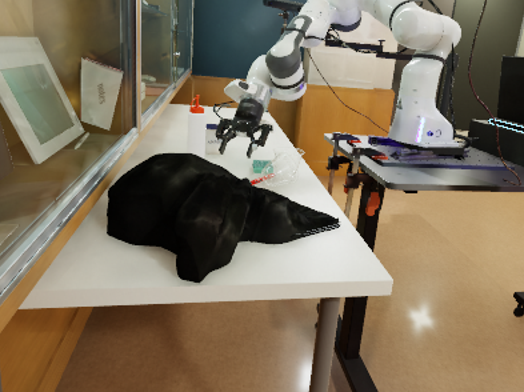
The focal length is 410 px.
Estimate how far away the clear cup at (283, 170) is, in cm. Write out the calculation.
Real size ≈ 10.1 cm
Opposite edges: (268, 186), (294, 160)
Apparent size = √((294 - 268)² + (186 - 160)²) = 37 px
Depth = focal length × real size / apparent size = 410 × 10.1 / 37 = 111.9 cm
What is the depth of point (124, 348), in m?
1.550
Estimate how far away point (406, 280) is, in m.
2.227
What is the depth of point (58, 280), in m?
0.615
